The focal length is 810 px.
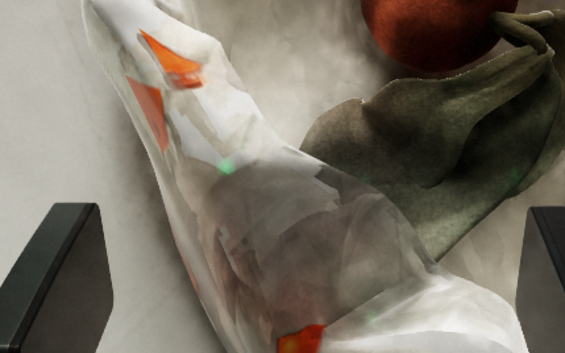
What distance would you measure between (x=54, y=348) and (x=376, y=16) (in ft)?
0.922

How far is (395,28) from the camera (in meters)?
0.362

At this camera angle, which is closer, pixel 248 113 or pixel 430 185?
pixel 248 113

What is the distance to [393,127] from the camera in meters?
0.376

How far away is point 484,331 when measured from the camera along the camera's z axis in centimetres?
31.7

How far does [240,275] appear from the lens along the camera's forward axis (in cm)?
32.9

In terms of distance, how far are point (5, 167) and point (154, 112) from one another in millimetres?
85

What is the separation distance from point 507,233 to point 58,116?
0.228m

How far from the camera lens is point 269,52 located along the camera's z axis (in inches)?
15.32

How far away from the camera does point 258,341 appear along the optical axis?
1.113 ft

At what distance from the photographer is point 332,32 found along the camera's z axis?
1.318 feet

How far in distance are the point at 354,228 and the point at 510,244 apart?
5.25 inches

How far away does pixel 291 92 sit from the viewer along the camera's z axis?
0.390 m

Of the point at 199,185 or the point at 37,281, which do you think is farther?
the point at 199,185

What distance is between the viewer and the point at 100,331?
13.6 cm

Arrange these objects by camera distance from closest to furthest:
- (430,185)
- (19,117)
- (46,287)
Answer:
(46,287)
(19,117)
(430,185)

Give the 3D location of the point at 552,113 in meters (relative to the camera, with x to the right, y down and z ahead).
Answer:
(0.128, -0.030, 0.379)

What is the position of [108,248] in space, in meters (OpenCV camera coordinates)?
(-0.075, 0.031, 0.359)

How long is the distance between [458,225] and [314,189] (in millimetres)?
97

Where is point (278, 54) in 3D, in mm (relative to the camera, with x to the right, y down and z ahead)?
(-2, -58, 390)

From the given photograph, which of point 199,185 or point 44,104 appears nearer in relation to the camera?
point 199,185

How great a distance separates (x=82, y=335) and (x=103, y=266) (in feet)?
0.047

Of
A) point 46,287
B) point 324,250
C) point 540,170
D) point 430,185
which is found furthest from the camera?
point 540,170
